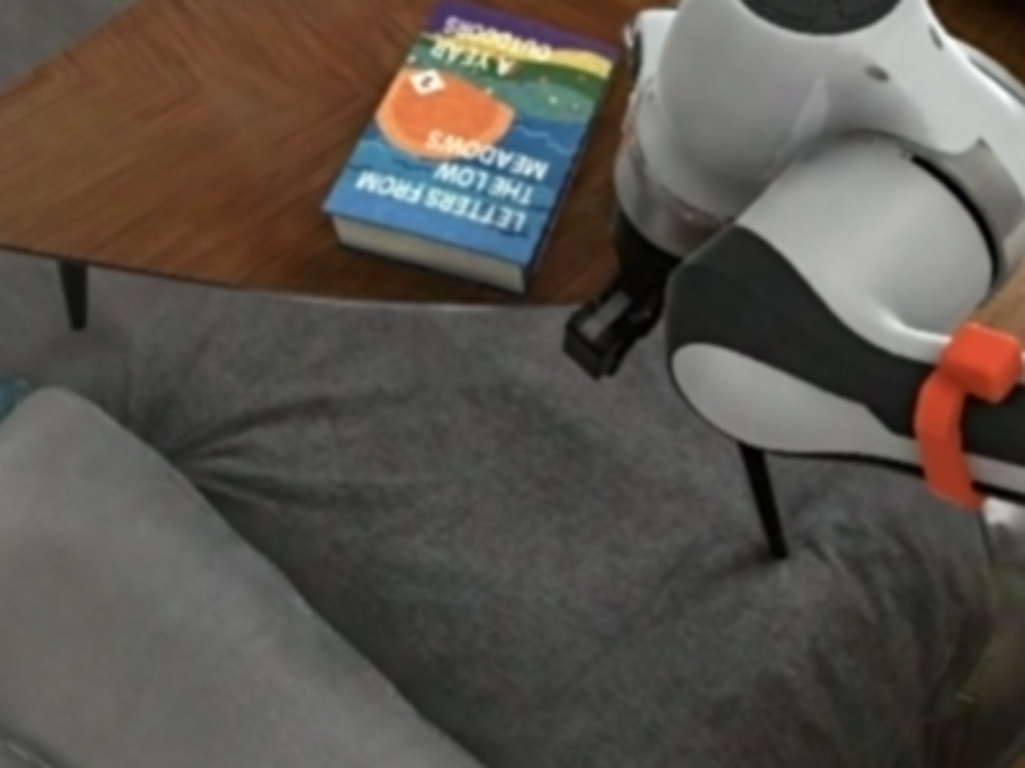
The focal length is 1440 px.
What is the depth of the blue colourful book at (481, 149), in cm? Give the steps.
Real size ~ 16.8 cm
Edges: (377, 109), (570, 184)
Apparent size = sqrt((570 - 377)**2 + (184 - 109)**2) = 207 px
Distance = focal length * real size / apparent size = 1440 * 16.8 / 207 = 116.9 cm
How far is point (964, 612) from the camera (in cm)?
142.3
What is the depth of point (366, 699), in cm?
126.3
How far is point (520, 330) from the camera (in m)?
1.621
